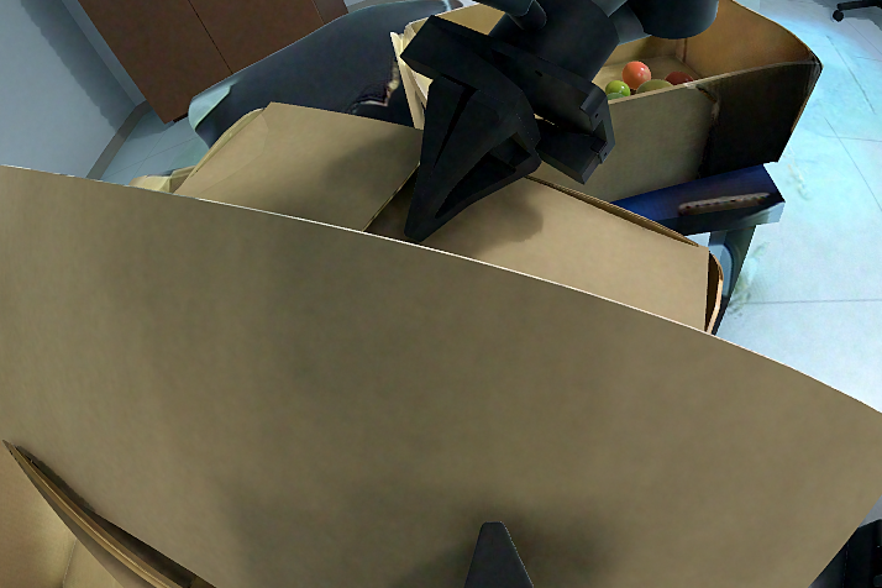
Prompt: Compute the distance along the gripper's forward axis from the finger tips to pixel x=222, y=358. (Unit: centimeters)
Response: 2.6 cm.

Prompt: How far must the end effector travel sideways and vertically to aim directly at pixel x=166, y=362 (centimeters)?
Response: Left by 9.1 cm / up by 2.9 cm.

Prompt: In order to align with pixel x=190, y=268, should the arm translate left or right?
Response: Left.

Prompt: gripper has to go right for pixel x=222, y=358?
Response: No.

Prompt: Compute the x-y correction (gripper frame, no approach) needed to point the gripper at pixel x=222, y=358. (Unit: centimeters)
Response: Left by 6.8 cm / up by 3.3 cm.

